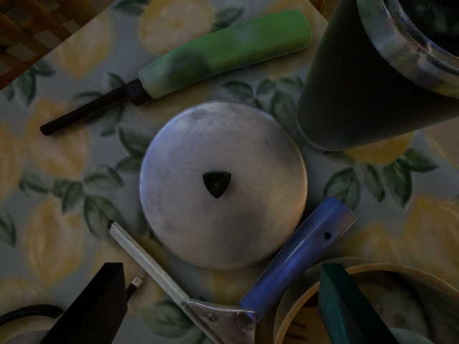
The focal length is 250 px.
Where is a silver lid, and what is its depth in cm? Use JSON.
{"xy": [233, 159], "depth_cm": 22.5}
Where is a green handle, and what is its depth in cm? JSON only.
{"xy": [236, 44], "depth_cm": 23.6}
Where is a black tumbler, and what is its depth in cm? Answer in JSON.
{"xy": [404, 94], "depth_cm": 9.9}
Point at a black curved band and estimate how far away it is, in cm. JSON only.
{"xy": [39, 308], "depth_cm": 24.0}
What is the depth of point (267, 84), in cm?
25.4
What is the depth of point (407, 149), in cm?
24.2
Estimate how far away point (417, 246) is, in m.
0.234
